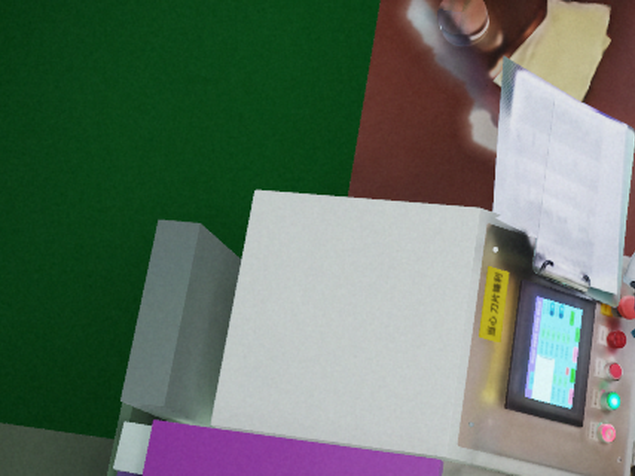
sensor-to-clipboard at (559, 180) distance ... 1.93 meters
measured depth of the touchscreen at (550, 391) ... 1.84 meters
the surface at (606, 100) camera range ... 2.40 meters
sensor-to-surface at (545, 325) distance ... 1.86 meters
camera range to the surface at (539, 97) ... 1.96 meters
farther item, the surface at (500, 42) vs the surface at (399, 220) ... the surface at (500, 42)
